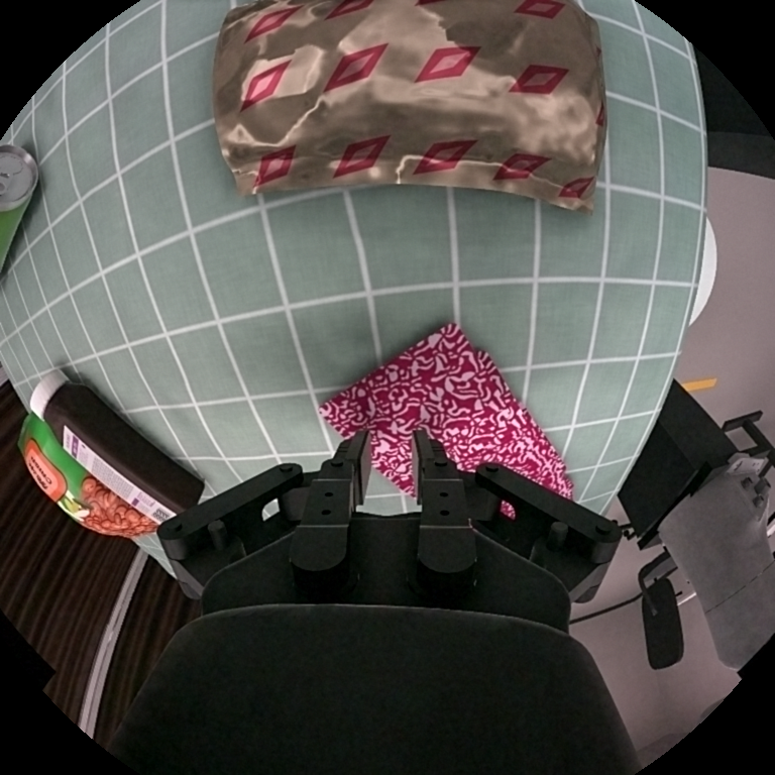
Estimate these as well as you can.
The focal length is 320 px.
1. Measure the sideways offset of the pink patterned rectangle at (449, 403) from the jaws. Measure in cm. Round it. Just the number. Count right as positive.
3
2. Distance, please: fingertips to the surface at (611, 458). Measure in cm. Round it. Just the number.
18
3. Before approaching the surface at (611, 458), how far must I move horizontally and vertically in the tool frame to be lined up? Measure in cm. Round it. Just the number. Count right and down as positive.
(17, 3)
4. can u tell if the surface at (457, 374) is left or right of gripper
right
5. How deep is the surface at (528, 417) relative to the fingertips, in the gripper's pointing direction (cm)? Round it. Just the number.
2
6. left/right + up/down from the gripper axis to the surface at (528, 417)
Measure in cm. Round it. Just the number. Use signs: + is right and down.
(8, -1)
